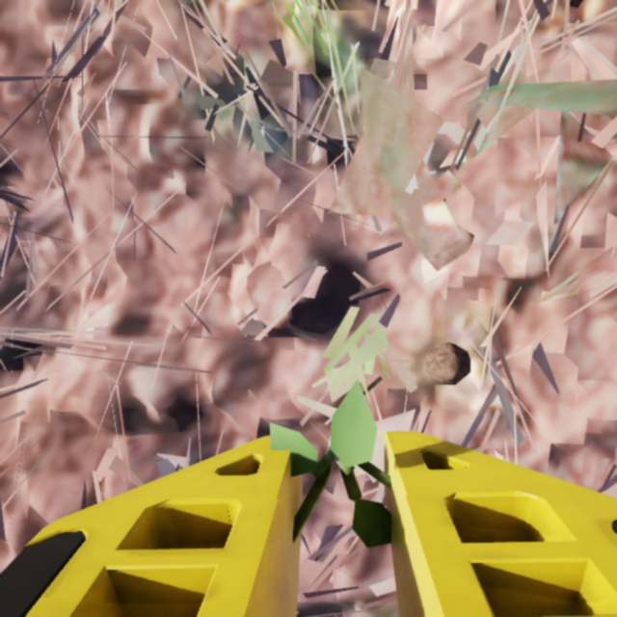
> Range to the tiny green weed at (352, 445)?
7.7 cm.
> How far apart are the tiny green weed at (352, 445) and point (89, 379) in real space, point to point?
13.5 cm.
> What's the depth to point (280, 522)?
7.3 cm.
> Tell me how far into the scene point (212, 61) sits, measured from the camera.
18.6 cm.
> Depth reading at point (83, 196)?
20.3 cm.
